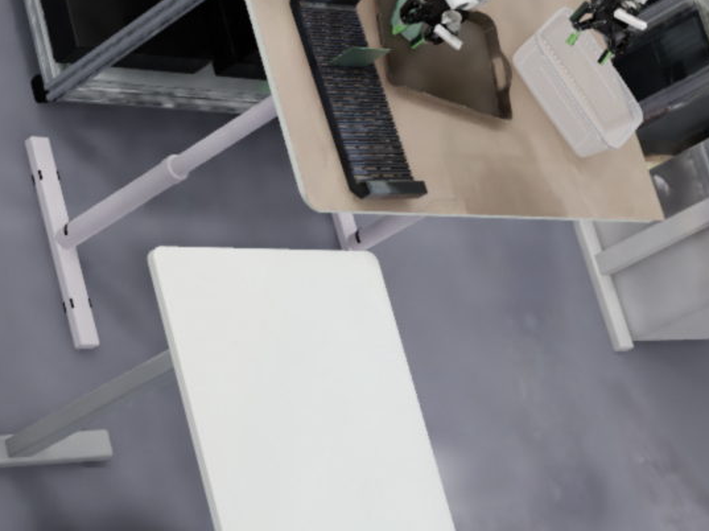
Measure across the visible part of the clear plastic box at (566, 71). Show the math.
Real size: about 34.9 cm
Edges: (537, 31), (620, 147)
Apparent size = sqrt((620 - 537)^2 + (147 - 31)^2) = 143 px
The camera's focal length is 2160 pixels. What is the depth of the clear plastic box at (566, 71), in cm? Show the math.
Depth = focal length * real size / apparent size = 2160 * 34.9 / 143 = 527.2 cm
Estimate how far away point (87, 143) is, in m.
5.20
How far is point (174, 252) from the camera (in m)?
3.96
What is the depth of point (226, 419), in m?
3.87
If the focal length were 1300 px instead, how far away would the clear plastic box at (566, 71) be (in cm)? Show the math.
Depth = focal length * real size / apparent size = 1300 * 34.9 / 143 = 317.3 cm
